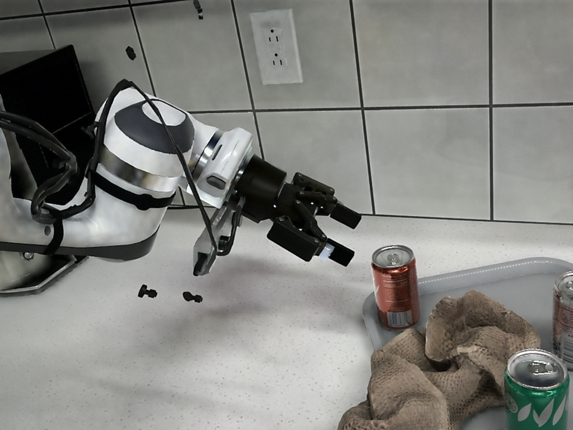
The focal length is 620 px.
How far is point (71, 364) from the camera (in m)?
0.88
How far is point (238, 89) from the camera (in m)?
1.10
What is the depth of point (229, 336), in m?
0.88
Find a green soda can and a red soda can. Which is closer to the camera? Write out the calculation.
Green soda can: pixel (546, 403), depth ≈ 56.6 cm
Red soda can: pixel (386, 259), depth ≈ 79.6 cm
Depths: 56.6 < 79.6
Closer: green soda can
